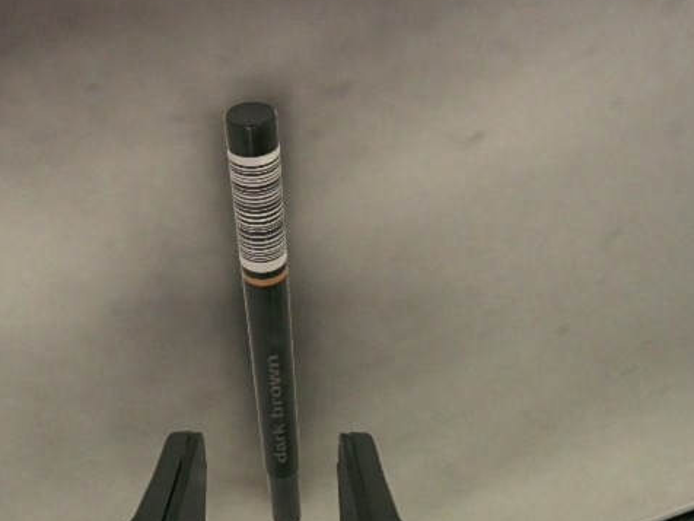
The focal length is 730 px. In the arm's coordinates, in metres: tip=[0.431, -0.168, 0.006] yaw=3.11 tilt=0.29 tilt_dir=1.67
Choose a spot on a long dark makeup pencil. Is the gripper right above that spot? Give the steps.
Long dark makeup pencil: pixel (263, 295)
Spot straight below the gripper: (271, 382)
Error right in the image ≈ -0.002 m
Error up in the image ≈ 0.029 m
Image right, in the arm's axes = (cos(yaw), sin(yaw)) = (cos(3.11), sin(3.11)) = (-1.000, 0.032)
Image up, in the arm's axes = (-sin(yaw), cos(yaw)) = (-0.032, -1.000)
Move = error right × image right + error up × image up = -0.002 × (-1.000, 0.032) + 0.029 × (-0.032, -1.000) = (0.001, -0.029) m
Goal = tip + move = (0.431, -0.168) + (0.001, -0.029) = (0.432, -0.197) m
Distance to move = √(0.001² + (-0.029)²) = 0.029 m
Lined up (within 0.02 m)? 0.029 ≥ 0.02, so no
